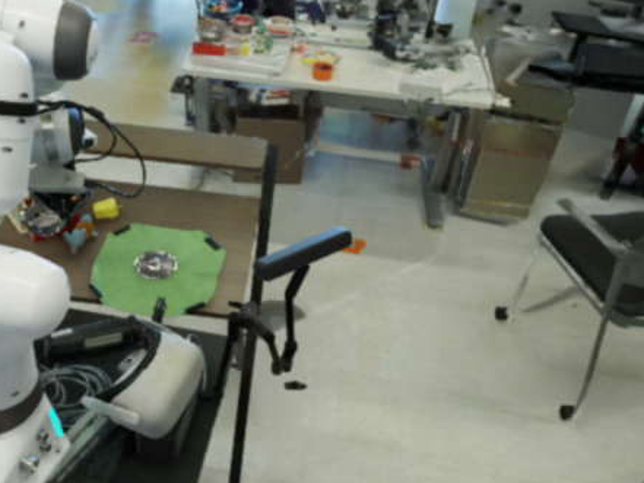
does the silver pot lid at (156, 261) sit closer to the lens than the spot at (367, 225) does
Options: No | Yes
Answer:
Yes
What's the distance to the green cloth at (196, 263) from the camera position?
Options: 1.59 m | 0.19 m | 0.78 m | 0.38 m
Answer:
1.59 m
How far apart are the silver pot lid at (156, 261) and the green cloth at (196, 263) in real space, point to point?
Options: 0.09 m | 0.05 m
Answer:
0.09 m
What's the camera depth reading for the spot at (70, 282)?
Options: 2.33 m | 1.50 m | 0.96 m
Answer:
1.50 m
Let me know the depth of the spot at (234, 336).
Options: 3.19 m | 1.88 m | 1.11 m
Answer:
1.11 m
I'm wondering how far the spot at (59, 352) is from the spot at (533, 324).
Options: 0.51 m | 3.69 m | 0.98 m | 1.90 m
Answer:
1.90 m
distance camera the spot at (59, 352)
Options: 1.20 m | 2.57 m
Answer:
1.20 m
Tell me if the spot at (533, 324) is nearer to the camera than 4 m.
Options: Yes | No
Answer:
Yes
